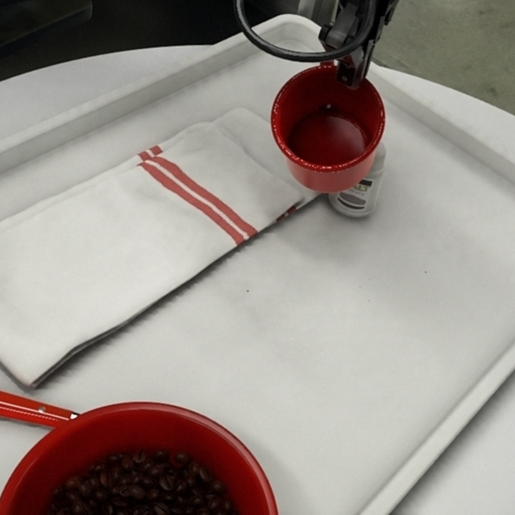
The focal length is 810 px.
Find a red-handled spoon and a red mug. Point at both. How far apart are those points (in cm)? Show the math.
Red-handled spoon: pixel (11, 402), depth: about 55.5 cm
Red mug: pixel (348, 123), depth: about 73.0 cm
Offset in the image plane: about 31.9 cm
Depth offset = 73.0 - 55.5 = 17.5 cm
Distance = sqrt(offset in the image plane^2 + depth offset^2) = sqrt(31.9^2 + 17.5^2) = 36.4 cm
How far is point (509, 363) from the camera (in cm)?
64.4
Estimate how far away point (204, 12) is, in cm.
230.9
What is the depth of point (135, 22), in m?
2.21
